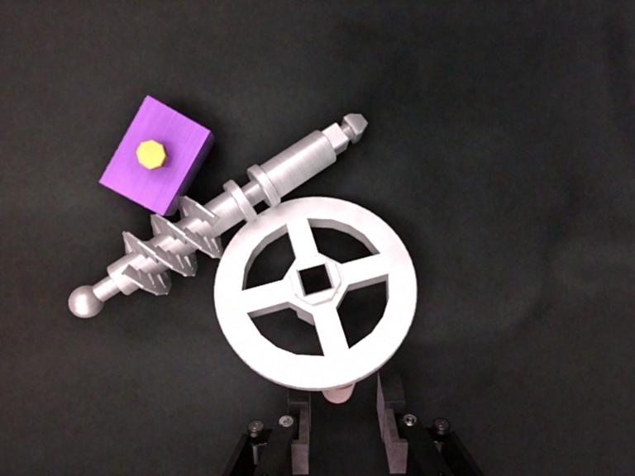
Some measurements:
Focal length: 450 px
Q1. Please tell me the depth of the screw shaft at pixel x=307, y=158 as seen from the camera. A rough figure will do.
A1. About 17 centimeters.

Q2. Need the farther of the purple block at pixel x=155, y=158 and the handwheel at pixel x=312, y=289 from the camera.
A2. The handwheel.

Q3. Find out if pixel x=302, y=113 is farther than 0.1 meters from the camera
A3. Yes.

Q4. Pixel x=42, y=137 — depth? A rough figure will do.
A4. About 17 centimeters.

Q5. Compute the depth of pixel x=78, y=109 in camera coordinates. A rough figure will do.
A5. About 17 centimeters.

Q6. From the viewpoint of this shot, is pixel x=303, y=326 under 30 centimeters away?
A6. Yes.

